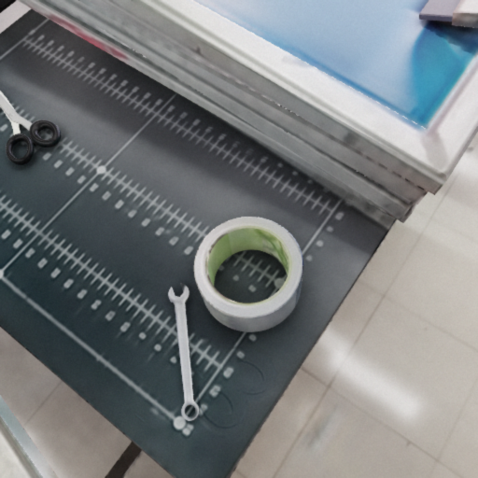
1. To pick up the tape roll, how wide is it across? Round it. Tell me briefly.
Just about 10 cm.
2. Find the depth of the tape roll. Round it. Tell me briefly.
Somewhere near 40 cm.
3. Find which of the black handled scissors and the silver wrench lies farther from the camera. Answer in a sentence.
My answer is the black handled scissors.
